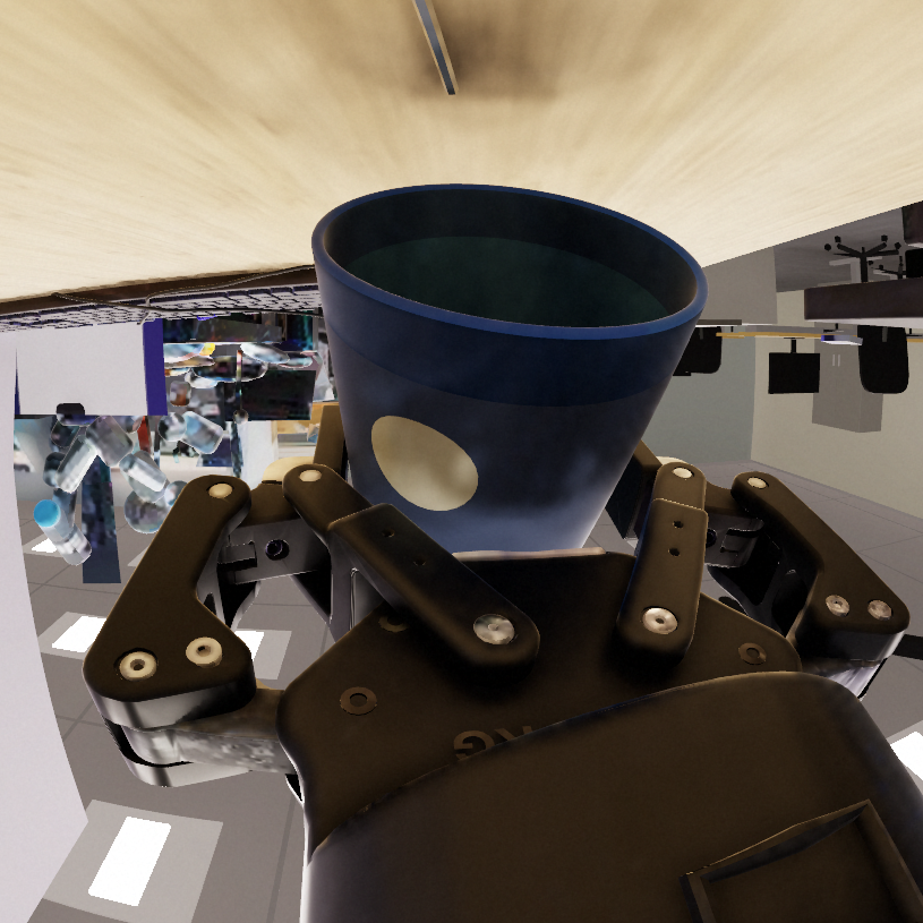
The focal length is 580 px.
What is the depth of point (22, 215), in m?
0.212
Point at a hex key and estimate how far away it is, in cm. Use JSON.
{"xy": [447, 80], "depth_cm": 12.0}
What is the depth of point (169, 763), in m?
0.073
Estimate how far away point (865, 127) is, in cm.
11.8
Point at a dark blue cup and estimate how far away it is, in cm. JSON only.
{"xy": [509, 417], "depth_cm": 9.6}
